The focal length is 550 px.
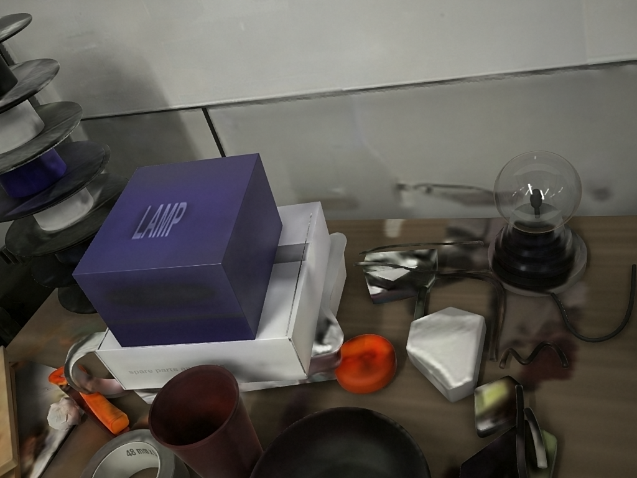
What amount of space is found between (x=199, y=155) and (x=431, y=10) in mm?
478

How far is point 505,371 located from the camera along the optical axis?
0.602 meters

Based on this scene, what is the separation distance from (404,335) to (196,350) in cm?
26.0

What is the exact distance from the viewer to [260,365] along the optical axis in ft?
1.834

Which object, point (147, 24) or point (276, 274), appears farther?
point (147, 24)

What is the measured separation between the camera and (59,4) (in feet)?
2.734

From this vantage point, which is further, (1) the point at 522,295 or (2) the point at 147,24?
(2) the point at 147,24

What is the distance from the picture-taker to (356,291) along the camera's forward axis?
2.470ft

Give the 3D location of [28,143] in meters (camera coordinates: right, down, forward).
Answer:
(-0.388, -0.128, 0.731)

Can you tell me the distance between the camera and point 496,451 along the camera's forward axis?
1.690ft

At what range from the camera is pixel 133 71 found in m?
0.880

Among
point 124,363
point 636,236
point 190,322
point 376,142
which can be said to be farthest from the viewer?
point 376,142

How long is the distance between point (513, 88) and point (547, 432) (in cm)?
44.6

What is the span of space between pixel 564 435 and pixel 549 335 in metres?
0.124

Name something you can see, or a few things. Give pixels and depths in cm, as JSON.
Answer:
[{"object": "filament spool", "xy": [80, 210], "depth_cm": 82.0}, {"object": "purple box", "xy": [197, 276], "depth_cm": 48.4}, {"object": "dark red cup", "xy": [218, 446], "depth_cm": 49.1}, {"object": "white box", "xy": [296, 310], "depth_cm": 54.9}, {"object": "plasma ball lamp", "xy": [549, 243], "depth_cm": 64.7}]

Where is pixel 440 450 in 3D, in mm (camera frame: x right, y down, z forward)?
(124, 214, 553)

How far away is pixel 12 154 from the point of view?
715 millimetres

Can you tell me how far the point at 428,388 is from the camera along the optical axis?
61.0 centimetres
